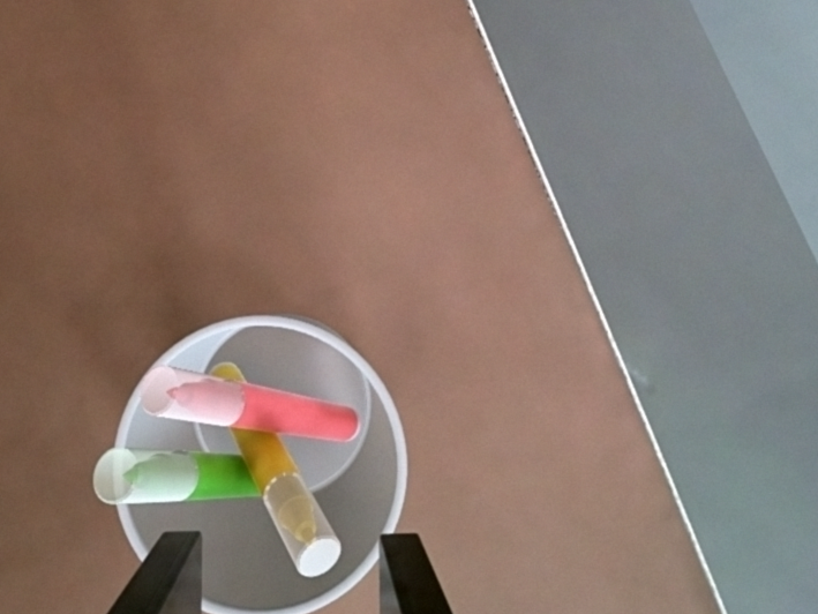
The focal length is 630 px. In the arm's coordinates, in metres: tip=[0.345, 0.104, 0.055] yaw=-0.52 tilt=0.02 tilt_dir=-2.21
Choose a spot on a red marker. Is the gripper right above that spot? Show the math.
Red marker: pixel (312, 417)
Spot straight below the gripper: (310, 426)
Error right in the picture ≈ 0.000 m
Error up in the picture ≈ 0.004 m
Picture right, in the arm's axes = (cos(yaw), sin(yaw)) = (cos(-0.52), sin(-0.52)) = (0.868, -0.497)
Picture up, in the arm's axes = (-sin(yaw), cos(yaw)) = (0.497, 0.868)
Move = error right * picture right + error up * picture up = 0.000 * (0.868, -0.497) + 0.004 * (0.497, 0.868) = (0.002, 0.003) m
New position = tip + move = (0.345, 0.104) + (0.002, 0.003) = (0.347, 0.107) m
Length of the move = sqrt(0.002^2 + 0.003^2) = 0.004 m
Lined up (within 0.02 m)? 0.004 < 0.02, so yes
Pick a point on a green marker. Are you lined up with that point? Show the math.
Green marker: pixel (208, 471)
Spot straight below the gripper: (310, 426)
Error right in the picture ≈ -0.032 m
Error up in the picture ≈ -0.006 m
Picture right, in the arm's axes = (cos(yaw), sin(yaw)) = (cos(-0.52), sin(-0.52)) = (0.868, -0.497)
Picture up, in the arm's axes = (-sin(yaw), cos(yaw)) = (0.497, 0.868)
Move = error right * picture right + error up * picture up = -0.032 * (0.868, -0.497) + (-0.006) * (0.497, 0.868) = (-0.031, 0.011) m
New position = tip + move = (0.345, 0.104) + (-0.031, 0.011) = (0.314, 0.115) m
Length of the move = sqrt((-0.031)^2 + 0.011^2) = 0.033 m
Lined up (within 0.02 m)? 0.033 >= 0.02, so no
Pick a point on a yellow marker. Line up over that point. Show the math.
Yellow marker: pixel (277, 487)
Spot straight below the gripper: (310, 426)
Error right in the picture ≈ -0.011 m
Error up in the picture ≈ -0.012 m
Picture right, in the arm's axes = (cos(yaw), sin(yaw)) = (cos(-0.52), sin(-0.52)) = (0.868, -0.497)
Picture up, in the arm's axes = (-sin(yaw), cos(yaw)) = (0.497, 0.868)
Move = error right * picture right + error up * picture up = -0.011 * (0.868, -0.497) + (-0.012) * (0.497, 0.868) = (-0.016, -0.005) m
New position = tip + move = (0.345, 0.104) + (-0.016, -0.005) = (0.329, 0.099) m
Length of the move = sqrt((-0.016)^2 + (-0.005)^2) = 0.017 m
Lined up to begin with (within 0.02 m)? 0.017 < 0.02, so yes
